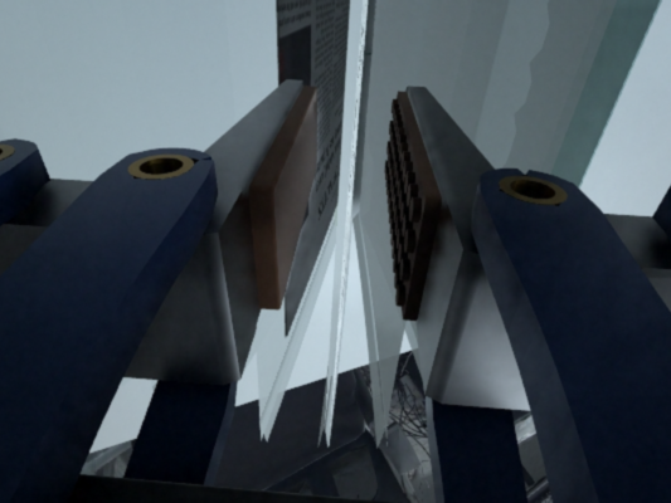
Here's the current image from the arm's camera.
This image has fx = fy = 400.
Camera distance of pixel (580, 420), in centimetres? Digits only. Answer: 1.8
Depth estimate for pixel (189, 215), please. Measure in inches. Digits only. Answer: 1.3
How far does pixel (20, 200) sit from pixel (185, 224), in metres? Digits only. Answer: 0.020
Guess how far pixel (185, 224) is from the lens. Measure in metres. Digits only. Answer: 0.032
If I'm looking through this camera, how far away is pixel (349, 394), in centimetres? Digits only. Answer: 103.6
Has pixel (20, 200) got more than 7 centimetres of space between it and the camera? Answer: no
